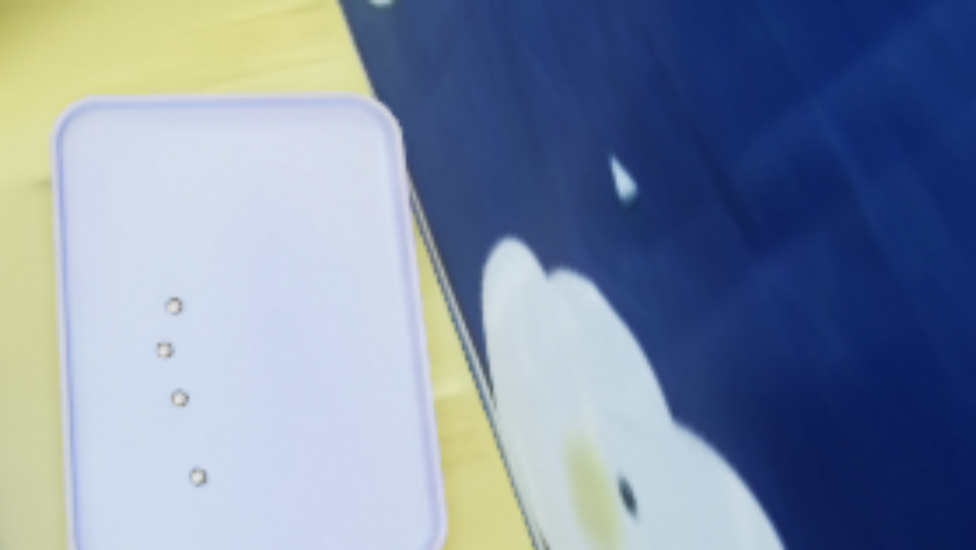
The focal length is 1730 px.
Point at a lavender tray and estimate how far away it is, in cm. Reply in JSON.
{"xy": [344, 446], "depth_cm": 102.1}
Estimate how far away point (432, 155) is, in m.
1.052
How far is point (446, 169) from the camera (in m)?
1.035
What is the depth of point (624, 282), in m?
0.815
